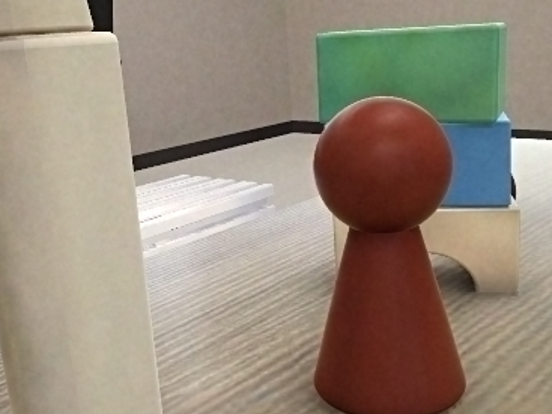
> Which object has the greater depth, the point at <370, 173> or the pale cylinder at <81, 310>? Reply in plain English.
The point at <370, 173> is further.
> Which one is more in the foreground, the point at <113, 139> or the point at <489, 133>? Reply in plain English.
That would be the point at <113, 139>.
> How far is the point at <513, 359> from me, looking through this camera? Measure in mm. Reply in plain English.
About 182 millimetres.
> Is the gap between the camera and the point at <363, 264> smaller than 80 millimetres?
No.
